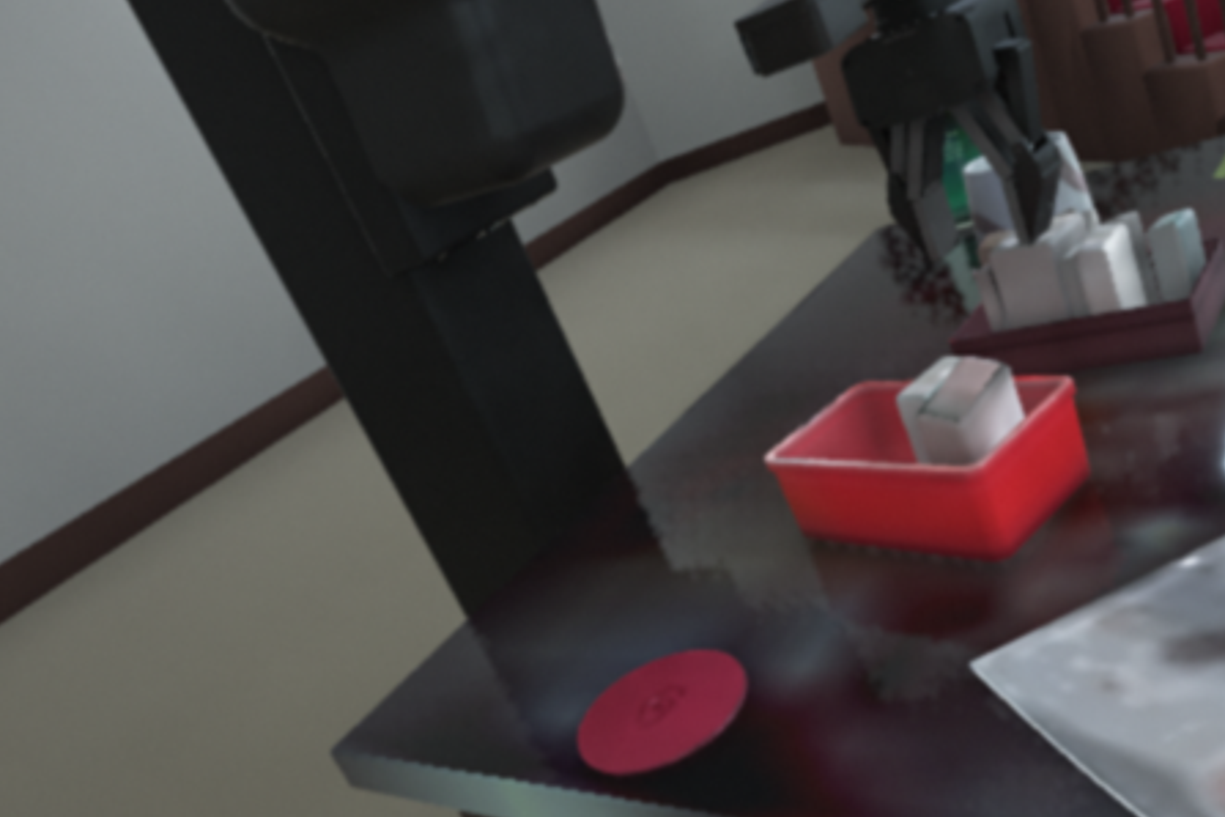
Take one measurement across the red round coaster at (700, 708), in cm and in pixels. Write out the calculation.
Real size ≈ 8.9 cm
Edges: (581, 753), (744, 671)
Apparent size = sqrt((744 - 581)^2 + (753 - 671)^2) = 182 px
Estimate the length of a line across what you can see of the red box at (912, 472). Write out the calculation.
Real size ≈ 16.2 cm
Edges: (776, 477), (1087, 466)
Apparent size = sqrt((1087 - 776)^2 + (477 - 466)^2) = 311 px
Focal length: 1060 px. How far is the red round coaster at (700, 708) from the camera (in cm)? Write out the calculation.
Depth = focal length * real size / apparent size = 1060 * 8.9 / 182 = 51.8 cm
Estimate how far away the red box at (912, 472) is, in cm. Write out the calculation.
Depth = focal length * real size / apparent size = 1060 * 16.2 / 311 = 55.2 cm
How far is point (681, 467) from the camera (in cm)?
81.2
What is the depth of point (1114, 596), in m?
0.447
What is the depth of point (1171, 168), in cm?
97.4
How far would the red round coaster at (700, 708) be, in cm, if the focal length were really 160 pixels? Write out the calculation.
Depth = focal length * real size / apparent size = 160 * 8.9 / 182 = 7.8 cm
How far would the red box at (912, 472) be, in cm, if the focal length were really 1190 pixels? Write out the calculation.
Depth = focal length * real size / apparent size = 1190 * 16.2 / 311 = 62.0 cm
